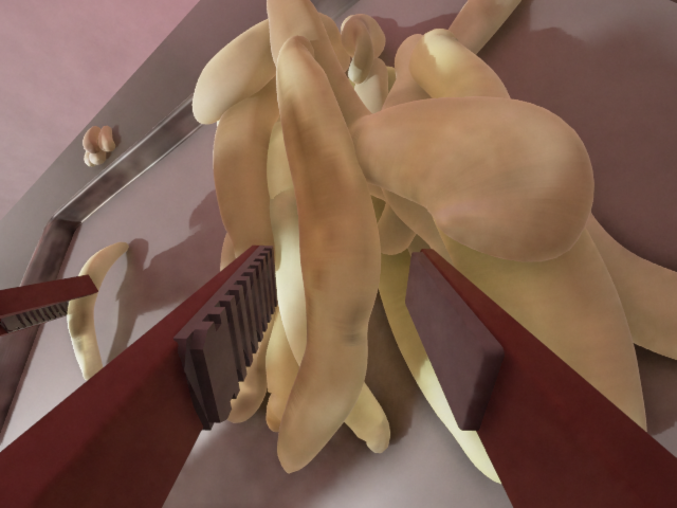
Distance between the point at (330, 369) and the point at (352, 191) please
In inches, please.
about 2.3 inches
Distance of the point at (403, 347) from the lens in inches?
about 4.0 inches
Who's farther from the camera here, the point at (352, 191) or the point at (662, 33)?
the point at (662, 33)
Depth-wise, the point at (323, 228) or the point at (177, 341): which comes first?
the point at (177, 341)
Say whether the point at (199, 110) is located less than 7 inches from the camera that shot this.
yes
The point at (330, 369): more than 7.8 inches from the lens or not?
no
